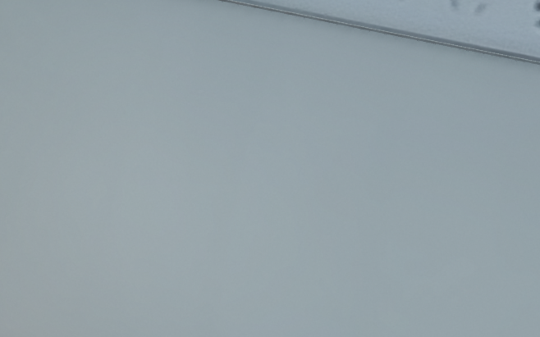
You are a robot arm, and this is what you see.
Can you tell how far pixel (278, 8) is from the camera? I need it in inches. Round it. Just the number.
21
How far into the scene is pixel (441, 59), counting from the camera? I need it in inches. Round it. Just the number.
20
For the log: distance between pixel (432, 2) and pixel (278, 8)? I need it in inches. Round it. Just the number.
3
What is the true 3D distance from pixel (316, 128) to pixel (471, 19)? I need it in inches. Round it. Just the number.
4
